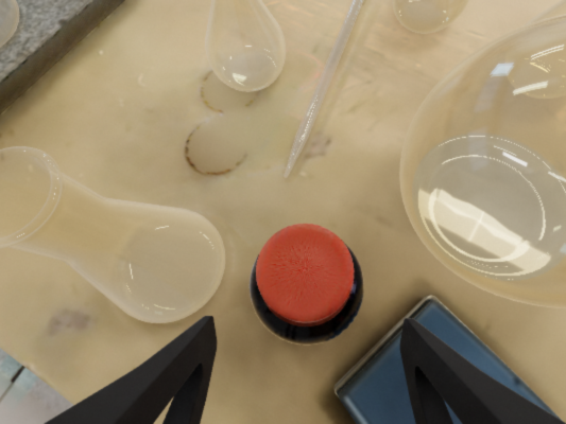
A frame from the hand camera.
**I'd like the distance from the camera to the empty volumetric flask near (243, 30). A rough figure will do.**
Close to 7 inches.

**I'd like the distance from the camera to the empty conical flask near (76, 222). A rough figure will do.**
Close to 4 inches.

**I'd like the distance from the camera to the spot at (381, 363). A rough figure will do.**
Close to 6 inches.

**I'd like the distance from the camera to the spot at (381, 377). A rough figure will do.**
Close to 6 inches.

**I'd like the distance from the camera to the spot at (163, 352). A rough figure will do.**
Close to 3 inches.

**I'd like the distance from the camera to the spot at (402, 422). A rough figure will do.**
Close to 6 inches.

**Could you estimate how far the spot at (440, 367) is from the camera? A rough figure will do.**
About 3 inches.

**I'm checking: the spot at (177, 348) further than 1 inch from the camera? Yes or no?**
Yes.

